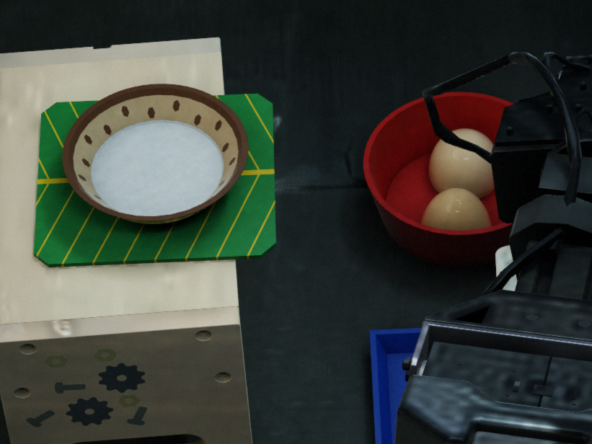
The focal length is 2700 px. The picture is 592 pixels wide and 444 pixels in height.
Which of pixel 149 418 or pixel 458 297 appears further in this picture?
pixel 458 297

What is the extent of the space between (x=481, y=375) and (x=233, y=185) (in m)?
0.467

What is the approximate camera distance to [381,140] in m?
1.579

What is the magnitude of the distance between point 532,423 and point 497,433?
1.3 centimetres

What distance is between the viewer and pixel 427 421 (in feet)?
3.074

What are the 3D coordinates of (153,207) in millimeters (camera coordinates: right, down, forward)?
(-74, -8, 1407)

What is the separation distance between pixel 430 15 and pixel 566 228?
62.1 cm

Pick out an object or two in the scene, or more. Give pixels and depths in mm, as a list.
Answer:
- spotted round container (143, 165): 1427 mm

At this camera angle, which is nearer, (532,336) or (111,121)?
(532,336)

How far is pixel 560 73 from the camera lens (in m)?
1.256

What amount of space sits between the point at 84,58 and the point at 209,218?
14.3 centimetres

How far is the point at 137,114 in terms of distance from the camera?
4.740 ft

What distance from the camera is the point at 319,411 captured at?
1.493 metres

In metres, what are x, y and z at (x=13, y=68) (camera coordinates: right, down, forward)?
(-0.157, -0.085, 1.498)

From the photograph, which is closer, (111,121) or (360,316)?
(111,121)

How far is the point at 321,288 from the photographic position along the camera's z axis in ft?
5.090

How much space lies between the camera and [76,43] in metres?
1.690

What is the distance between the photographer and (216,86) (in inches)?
58.39
